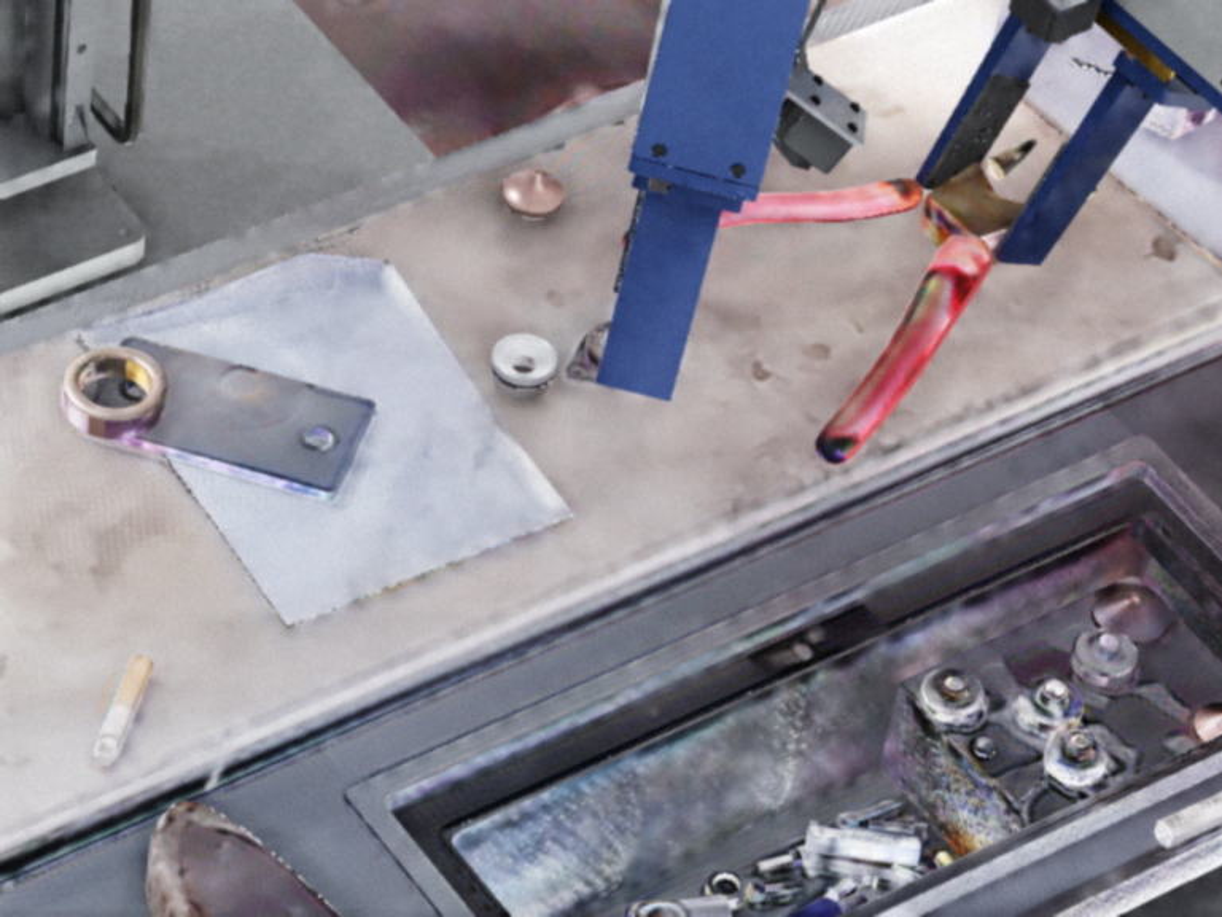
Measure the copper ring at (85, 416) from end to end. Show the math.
Physical span ≈ 3.9 cm
Endpoints: (62, 392), (167, 392)
Apparent span = 167 - 62 = 105 px
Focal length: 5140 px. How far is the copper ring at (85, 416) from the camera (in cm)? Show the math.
Distance = focal length × physical span / apparent span = 5140 × 3.9 / 105 = 190.9 cm
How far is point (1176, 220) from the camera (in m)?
2.091
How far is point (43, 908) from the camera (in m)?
1.793
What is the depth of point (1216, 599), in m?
1.987
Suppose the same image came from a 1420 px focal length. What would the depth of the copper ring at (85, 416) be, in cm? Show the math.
Distance = focal length × physical span / apparent span = 1420 × 3.9 / 105 = 52.7 cm
